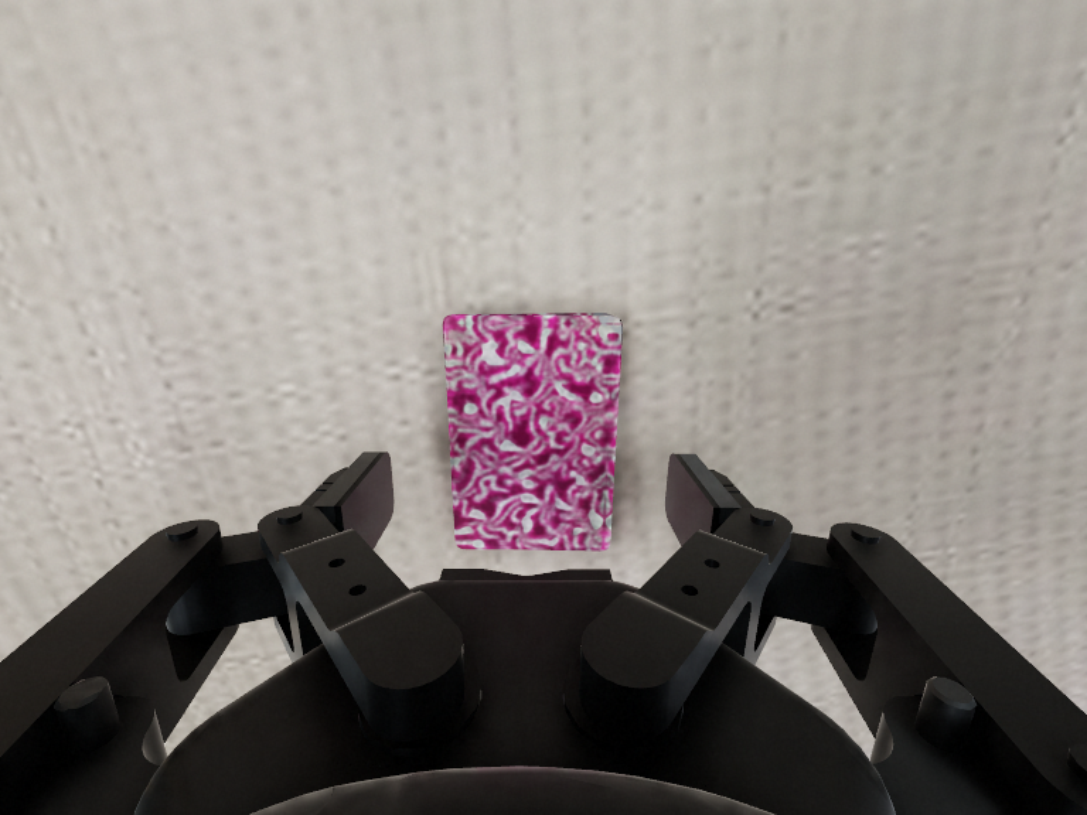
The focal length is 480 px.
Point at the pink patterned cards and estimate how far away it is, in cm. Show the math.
Location: (552, 391)
Edges: (532, 315), (532, 550)
Apparent size = 550 − 315 = 235 px
Actual size ≈ 8.7 cm
Depth = focal length × actual size ÷ apparent size = 480 × 8.7 ÷ 235 = 17.8 cm
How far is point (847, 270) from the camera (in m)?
0.158
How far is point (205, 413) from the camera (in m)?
0.169
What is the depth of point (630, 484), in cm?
17.9
